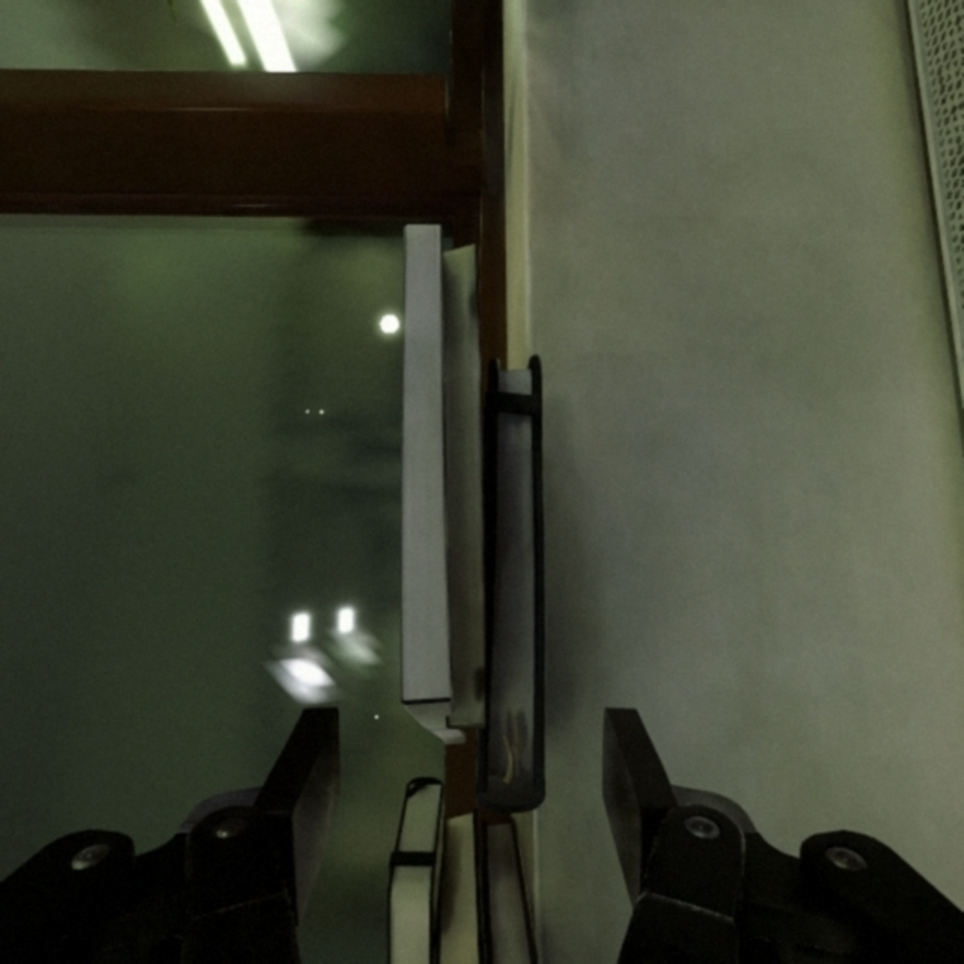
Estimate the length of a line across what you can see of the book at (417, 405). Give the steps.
Actual span ≈ 13.5 cm
Endpoints: (409, 224), (434, 733)
Span in the image = √((434 - 409)² + (733 - 224)²) = 510 px
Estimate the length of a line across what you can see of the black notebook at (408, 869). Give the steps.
Actual span ≈ 1.9 cm
Endpoints: (388, 868), (439, 872)
Span in the image = √((439 - 388)² + (872 - 868)²) = 51 px
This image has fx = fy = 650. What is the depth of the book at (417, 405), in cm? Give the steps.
Distance = focal length · actual span / span in the image = 650 · 13.5 / 510 = 17.2 cm
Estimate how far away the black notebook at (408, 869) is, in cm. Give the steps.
Distance = focal length · actual span / span in the image = 650 · 1.9 / 51 = 24.2 cm
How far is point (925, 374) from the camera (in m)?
0.283
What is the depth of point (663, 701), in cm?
25.9
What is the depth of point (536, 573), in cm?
20.1
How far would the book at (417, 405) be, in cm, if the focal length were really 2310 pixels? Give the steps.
Distance = focal length · actual span / span in the image = 2310 · 13.5 / 510 = 61.1 cm
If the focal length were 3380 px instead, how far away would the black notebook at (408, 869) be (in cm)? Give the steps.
Distance = focal length · actual span / span in the image = 3380 · 1.9 / 51 = 125.9 cm
